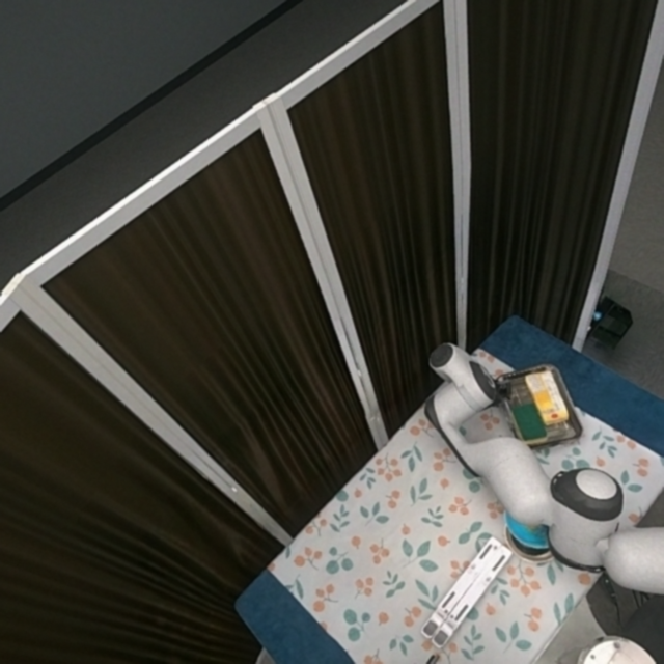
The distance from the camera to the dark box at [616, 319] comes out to 2.50 metres.
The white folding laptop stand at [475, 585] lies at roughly 1.35 metres from the camera.
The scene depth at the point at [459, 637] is 1.31 metres.
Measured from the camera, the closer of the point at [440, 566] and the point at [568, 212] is the point at [440, 566].
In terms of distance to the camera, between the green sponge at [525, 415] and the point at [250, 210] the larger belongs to the green sponge at [525, 415].
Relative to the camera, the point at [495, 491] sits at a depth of 1.12 metres.
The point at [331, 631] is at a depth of 1.38 metres.
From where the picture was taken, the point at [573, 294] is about 2.02 metres away.
